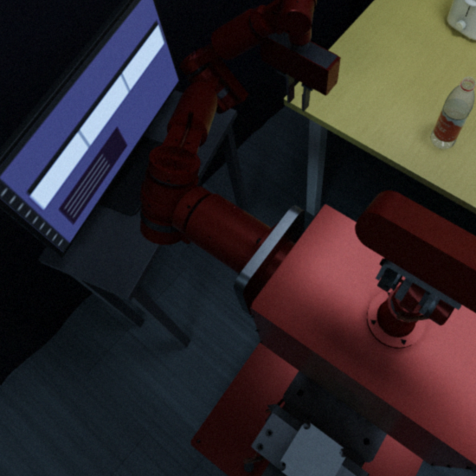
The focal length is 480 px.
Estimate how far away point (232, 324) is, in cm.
176.6
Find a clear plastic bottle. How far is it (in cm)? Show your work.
Location: (455, 118)
Edges: (443, 106), (466, 118)
Apparent size = √((466 - 443)² + (118 - 106)²) = 26 px
Actual size ≈ 6.0 cm
Depth = focal length · actual size / apparent size = 480 · 6.0 / 26 = 110.8 cm
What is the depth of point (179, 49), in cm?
144.1
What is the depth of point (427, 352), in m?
0.55
